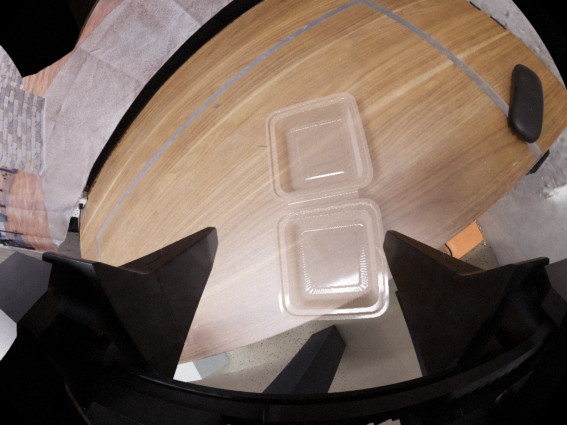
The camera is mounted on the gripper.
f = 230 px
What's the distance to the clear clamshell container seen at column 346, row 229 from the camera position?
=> around 11.9 inches
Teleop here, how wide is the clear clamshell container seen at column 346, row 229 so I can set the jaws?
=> around 4.5 inches
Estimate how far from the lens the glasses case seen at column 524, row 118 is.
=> around 7.0 inches
